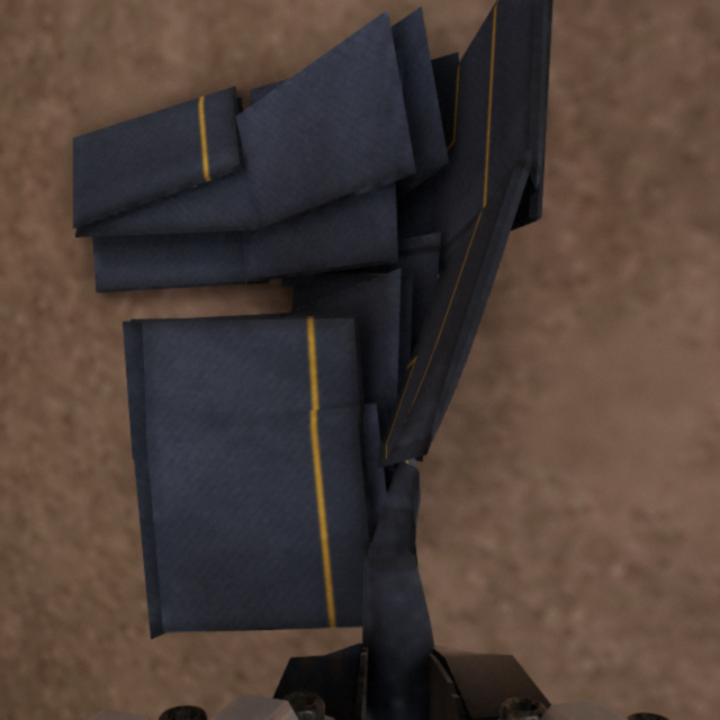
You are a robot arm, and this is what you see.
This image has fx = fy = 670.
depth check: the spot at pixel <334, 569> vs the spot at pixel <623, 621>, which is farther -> the spot at pixel <623, 621>
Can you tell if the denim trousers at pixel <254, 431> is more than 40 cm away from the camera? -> no
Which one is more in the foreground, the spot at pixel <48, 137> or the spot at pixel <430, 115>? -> the spot at pixel <430, 115>
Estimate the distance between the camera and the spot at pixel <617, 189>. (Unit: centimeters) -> 27.8 cm
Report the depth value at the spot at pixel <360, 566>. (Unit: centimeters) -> 23.0 cm
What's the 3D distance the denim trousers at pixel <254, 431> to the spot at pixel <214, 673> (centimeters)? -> 16.8 cm
